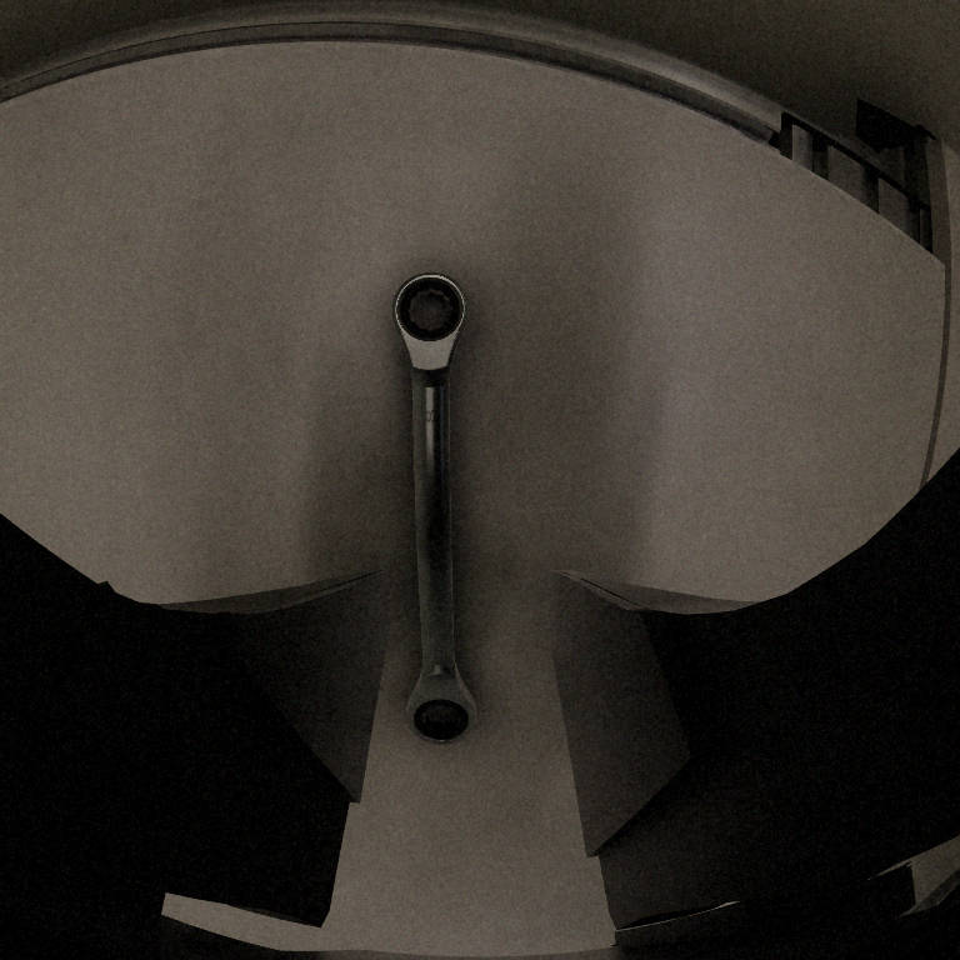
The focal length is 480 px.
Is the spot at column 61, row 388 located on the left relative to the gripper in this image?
Yes

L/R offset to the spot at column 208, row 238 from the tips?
0.076 metres left

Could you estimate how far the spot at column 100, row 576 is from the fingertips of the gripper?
~0.136 metres

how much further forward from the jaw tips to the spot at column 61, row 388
~0.038 metres

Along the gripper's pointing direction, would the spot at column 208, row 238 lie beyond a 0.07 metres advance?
No

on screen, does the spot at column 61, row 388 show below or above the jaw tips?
Above

